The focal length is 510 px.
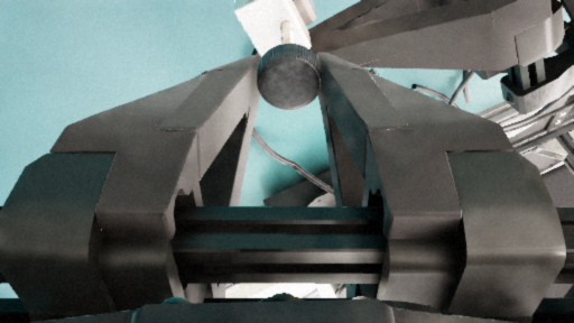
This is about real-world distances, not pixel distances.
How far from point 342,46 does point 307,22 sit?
0.022 m

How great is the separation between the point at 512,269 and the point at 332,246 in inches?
1.08

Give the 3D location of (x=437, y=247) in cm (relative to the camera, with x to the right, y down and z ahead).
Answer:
(2.4, 1.3, 8.0)

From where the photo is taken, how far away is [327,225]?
0.293 feet

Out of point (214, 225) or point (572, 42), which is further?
point (572, 42)

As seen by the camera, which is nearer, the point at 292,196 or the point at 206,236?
the point at 206,236

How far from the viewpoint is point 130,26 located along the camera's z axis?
291 millimetres

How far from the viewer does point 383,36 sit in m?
0.173

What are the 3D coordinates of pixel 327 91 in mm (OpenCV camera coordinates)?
(11, -19, 139)

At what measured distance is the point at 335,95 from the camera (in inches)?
4.87

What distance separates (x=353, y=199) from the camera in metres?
0.128

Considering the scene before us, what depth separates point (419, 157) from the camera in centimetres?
8.5

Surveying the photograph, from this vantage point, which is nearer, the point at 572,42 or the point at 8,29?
the point at 572,42

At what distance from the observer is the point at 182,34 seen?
1.021 feet

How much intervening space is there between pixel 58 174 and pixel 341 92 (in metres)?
0.062

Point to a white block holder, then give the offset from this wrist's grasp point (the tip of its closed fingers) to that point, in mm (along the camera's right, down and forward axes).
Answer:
(269, 29), offset (-6, -15, 15)

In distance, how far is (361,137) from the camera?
94 millimetres
